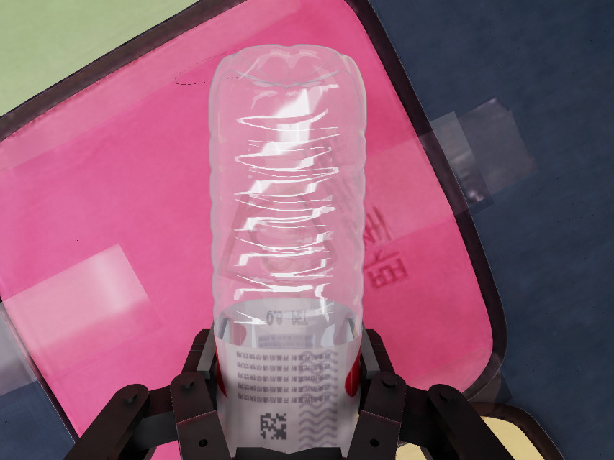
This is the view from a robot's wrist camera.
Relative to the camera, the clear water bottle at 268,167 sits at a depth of 12 cm.
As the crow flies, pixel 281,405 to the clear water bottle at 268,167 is 8 cm.
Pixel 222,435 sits 10 cm from the camera.
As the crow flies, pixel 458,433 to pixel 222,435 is 7 cm.
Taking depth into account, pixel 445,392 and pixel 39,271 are 25 cm apart.
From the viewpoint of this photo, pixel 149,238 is 23 cm away.
